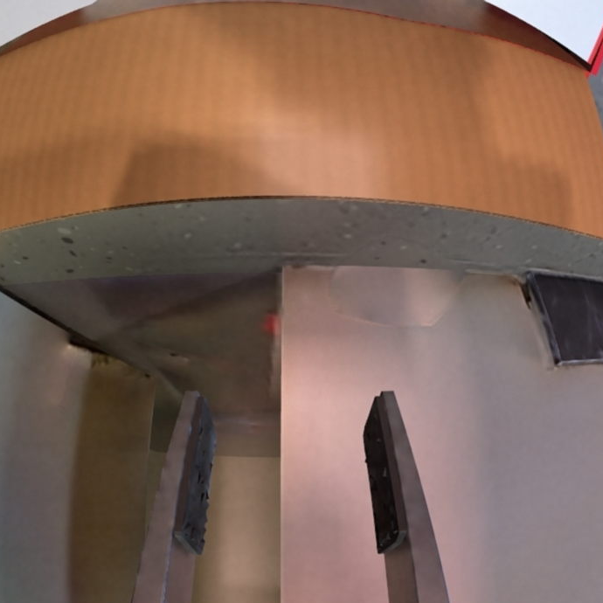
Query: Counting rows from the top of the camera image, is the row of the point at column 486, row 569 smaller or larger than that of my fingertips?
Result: larger
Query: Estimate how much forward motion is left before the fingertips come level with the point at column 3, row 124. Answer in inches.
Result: 3.0 inches
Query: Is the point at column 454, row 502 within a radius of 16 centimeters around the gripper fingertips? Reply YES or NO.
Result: NO
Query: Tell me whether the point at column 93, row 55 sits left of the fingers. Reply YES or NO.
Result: YES
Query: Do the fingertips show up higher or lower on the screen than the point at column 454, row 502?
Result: higher
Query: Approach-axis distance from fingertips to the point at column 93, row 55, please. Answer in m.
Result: 0.090 meters
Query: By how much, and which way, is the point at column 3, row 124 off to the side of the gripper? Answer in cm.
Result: 13.1 centimeters left
